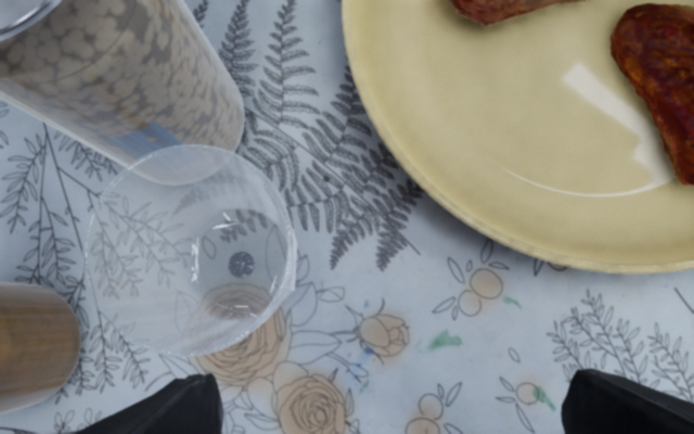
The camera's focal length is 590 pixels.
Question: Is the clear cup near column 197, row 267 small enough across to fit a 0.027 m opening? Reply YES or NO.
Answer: NO.

